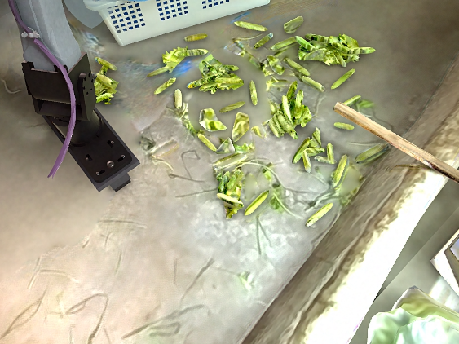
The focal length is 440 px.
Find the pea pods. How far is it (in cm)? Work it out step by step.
Pixel: (290, 112)
Endpoints: (277, 136), (303, 97)
Size in the image = √((303 − 277)² + (136 − 97)²) = 47 px
Actual size ≈ 10.6 cm
Depth = focal length × actual size / size in the image = 440 × 10.6 / 47 = 99.2 cm
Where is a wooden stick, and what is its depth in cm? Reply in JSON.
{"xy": [403, 146], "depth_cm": 81.7}
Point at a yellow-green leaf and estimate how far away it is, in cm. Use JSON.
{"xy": [238, 131], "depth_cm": 98.0}
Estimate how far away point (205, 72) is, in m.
1.051
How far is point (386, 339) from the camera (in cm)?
67.5
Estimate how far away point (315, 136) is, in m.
0.973
